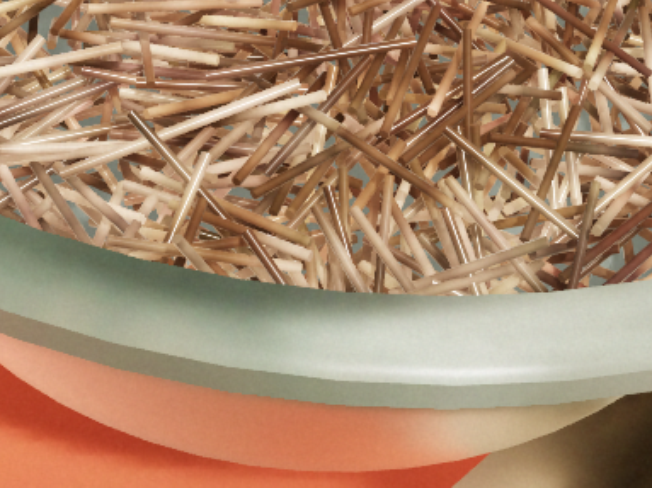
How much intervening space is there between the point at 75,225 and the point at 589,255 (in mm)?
107

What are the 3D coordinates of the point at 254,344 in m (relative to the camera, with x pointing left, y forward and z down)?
(0.010, 0.226, 0.014)

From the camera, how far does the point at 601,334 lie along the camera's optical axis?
0.229 metres

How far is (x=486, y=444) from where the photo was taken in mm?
332

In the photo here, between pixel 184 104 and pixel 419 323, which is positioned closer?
pixel 419 323

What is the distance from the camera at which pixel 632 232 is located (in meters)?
0.367

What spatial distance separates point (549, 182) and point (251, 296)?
0.456 feet

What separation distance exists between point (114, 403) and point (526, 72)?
0.414 ft

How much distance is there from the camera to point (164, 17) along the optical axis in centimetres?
38.6

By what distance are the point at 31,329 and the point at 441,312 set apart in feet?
0.188

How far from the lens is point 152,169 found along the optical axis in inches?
14.42

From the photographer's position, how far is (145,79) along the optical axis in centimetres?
36.4

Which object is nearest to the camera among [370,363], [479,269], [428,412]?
[370,363]

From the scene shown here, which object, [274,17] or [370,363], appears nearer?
[370,363]

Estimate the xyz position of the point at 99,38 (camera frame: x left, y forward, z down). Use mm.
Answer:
(51, 377, -46)

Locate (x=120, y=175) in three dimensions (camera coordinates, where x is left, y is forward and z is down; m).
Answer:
(0.048, 0.391, -0.016)

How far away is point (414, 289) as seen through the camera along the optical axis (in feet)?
1.115

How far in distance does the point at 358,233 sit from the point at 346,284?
3.8 cm

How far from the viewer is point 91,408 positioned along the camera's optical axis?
0.335m

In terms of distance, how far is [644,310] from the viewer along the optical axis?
0.761 ft

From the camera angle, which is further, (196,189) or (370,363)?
(196,189)

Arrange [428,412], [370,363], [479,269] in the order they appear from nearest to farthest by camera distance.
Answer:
[370,363], [428,412], [479,269]

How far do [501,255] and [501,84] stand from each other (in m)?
0.047
